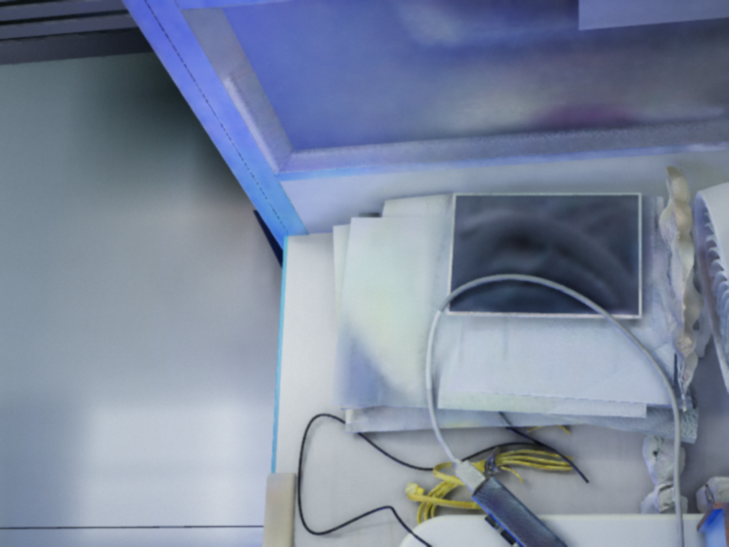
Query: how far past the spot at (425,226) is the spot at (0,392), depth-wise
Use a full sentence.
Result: The distance from the camera to the spot at (0,392) exceeds that to the spot at (425,226) by 0.95 m.
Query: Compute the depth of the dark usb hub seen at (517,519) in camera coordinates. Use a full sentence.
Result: The range from the camera to the dark usb hub seen at (517,519) is 0.96 m.
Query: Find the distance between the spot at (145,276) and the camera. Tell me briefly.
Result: The spot at (145,276) sits 2.07 m from the camera.
